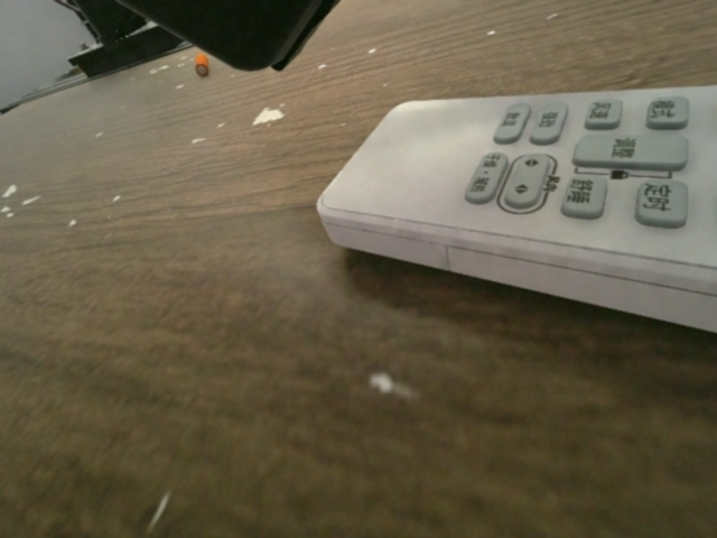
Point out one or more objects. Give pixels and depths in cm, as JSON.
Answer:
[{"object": "white remote control", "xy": [629, 226], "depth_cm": 5.1}]

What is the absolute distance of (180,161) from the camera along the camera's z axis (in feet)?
0.560

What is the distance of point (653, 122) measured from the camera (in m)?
0.063

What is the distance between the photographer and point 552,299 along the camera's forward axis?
65mm

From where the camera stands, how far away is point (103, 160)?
21.1 cm

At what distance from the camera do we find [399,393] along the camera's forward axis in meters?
0.062

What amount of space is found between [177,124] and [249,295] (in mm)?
184

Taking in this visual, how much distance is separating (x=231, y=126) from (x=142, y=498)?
0.177 metres

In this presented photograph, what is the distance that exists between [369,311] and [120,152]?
22.5 cm

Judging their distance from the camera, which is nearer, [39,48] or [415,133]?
[415,133]

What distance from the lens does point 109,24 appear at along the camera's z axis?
42.6 centimetres

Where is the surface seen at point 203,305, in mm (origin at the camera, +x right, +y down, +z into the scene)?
(-45, 11, 94)

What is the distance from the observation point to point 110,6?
1.369 ft

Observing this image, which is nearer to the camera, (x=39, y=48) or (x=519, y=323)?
(x=519, y=323)

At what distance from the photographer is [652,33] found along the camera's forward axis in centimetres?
11.8

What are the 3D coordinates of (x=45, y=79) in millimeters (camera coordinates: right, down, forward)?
(-612, -372, 630)

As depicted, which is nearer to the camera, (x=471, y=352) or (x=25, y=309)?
(x=471, y=352)

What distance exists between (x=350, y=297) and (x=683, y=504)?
0.208 feet
